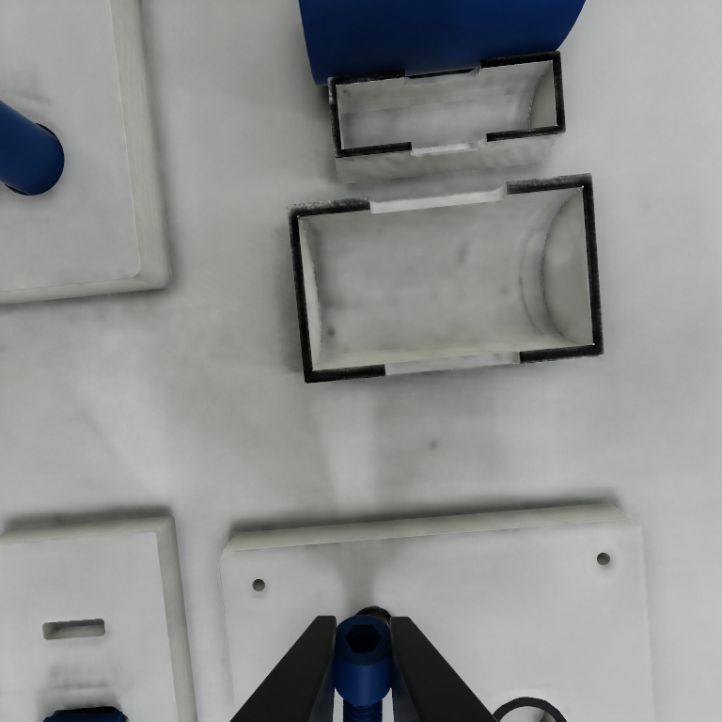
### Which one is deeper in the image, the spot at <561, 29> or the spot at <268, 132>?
spot at <268, 132>

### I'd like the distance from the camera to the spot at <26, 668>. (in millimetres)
91

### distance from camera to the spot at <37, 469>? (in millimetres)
98

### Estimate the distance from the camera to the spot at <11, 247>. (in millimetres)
82

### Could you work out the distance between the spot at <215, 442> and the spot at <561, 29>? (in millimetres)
130

